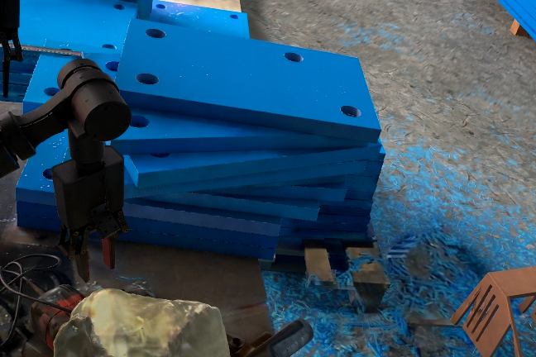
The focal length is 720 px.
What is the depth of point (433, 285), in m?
2.642
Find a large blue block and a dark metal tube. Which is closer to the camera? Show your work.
Large blue block: pixel (267, 94), depth ~ 137.2 cm
Dark metal tube: pixel (277, 348), depth ~ 123.5 cm
Comparison: 123.5 < 137.2
Answer: dark metal tube
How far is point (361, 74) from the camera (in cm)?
154.0
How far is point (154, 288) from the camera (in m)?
1.341
